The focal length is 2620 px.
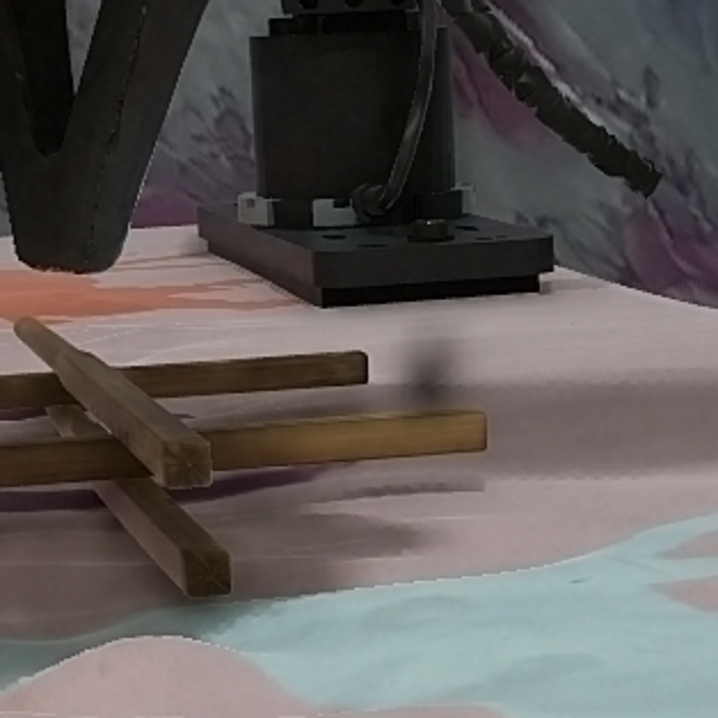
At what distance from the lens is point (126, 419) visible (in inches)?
16.31

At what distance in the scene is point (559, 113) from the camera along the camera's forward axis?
2.333ft

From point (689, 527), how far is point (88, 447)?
0.100 meters

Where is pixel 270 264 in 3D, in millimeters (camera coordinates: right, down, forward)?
(-26, -28, 781)

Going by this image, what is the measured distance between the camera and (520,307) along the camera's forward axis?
70.8 cm

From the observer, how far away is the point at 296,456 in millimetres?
437

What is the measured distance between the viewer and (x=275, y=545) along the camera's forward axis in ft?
1.346

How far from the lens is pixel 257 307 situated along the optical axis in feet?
2.432

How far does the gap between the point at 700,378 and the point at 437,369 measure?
61 mm

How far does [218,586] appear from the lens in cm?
37.1

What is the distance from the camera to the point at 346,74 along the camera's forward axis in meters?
0.784

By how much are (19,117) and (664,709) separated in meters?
0.103

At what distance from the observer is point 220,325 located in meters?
0.688

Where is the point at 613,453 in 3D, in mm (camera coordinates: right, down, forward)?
(47, 18, 486)

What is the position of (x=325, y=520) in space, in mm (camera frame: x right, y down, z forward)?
(-5, 26, 428)
